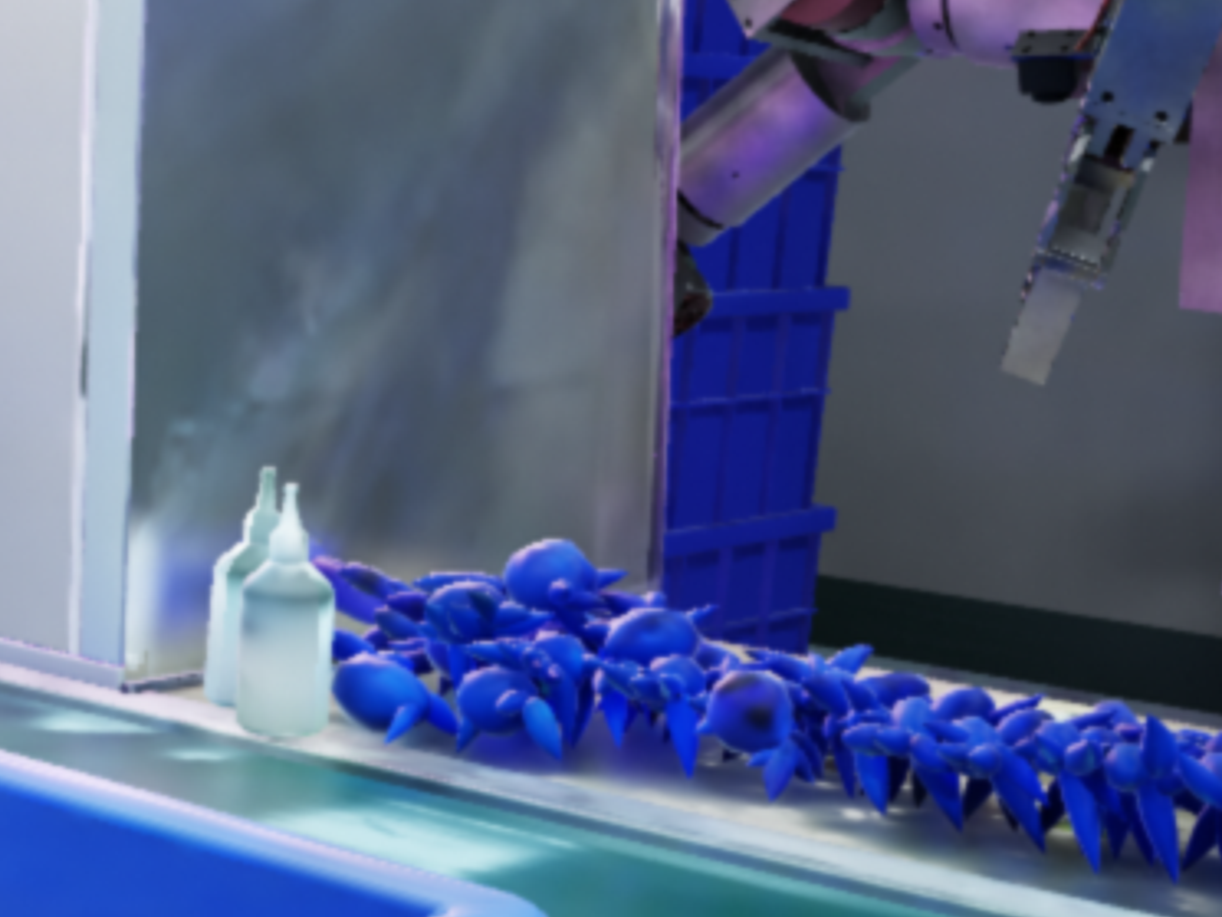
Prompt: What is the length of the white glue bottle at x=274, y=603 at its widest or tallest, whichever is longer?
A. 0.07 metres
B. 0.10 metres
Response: A. 0.07 metres

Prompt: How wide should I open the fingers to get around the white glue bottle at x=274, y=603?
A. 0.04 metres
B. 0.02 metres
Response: A. 0.04 metres

